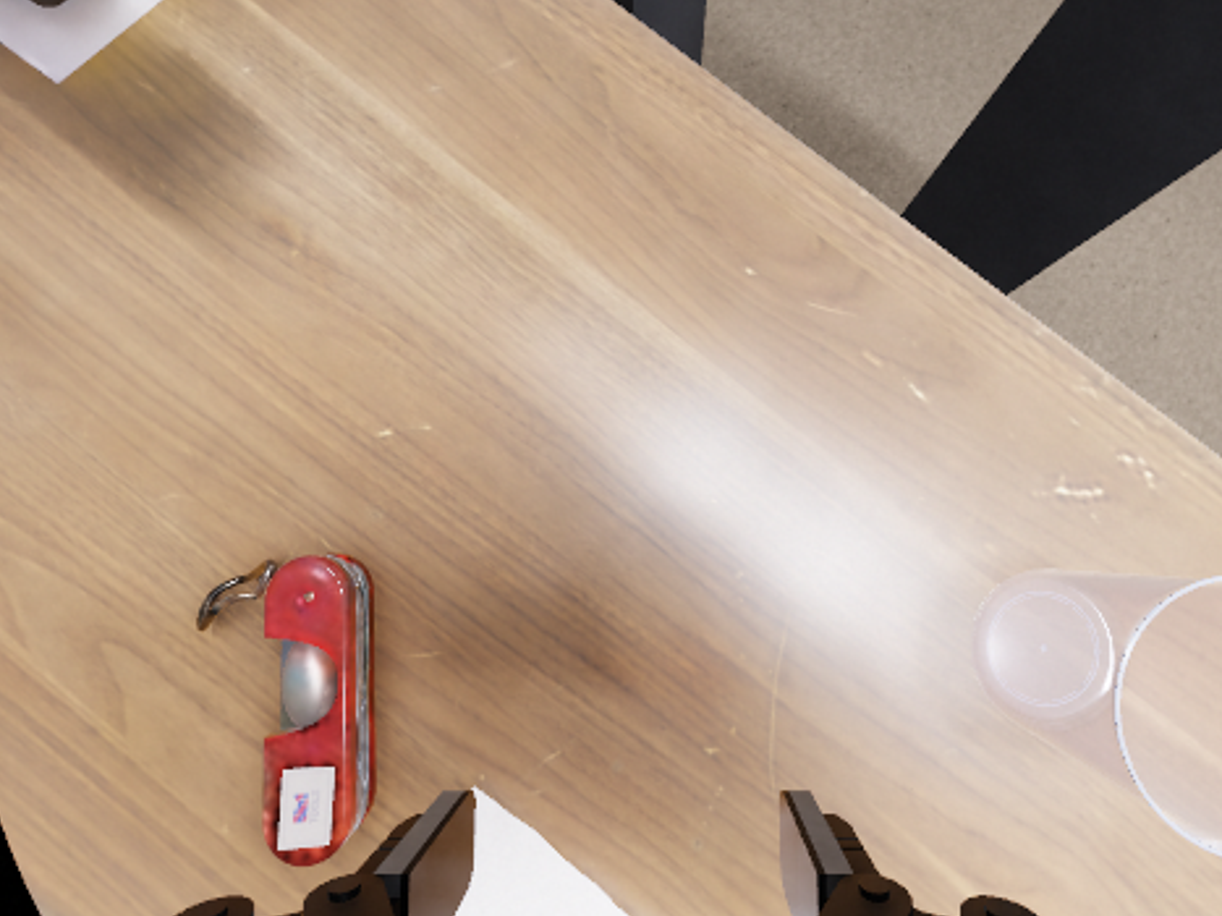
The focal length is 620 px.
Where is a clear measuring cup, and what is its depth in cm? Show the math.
Location: (1108, 655)
Endpoints: (1169, 823), (1175, 576)
Size in pixels = √((1175 − 1169)² + (823 − 576)²) = 247 px
Real size ≈ 6.9 cm
Depth = focal length × real size ÷ size in pixels = 620 × 6.9 ÷ 247 = 17.3 cm
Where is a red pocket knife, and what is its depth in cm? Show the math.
Location: (315, 723)
Endpoints: (284, 565), (289, 863)
Size in pixels = √((289 − 284)² + (863 − 565)²) = 298 px
Real size ≈ 10.9 cm
Depth = focal length × real size ÷ size in pixels = 620 × 10.9 ÷ 298 = 22.7 cm
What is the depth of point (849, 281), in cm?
28.1
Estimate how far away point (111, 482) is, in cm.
26.9
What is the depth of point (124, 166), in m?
0.284
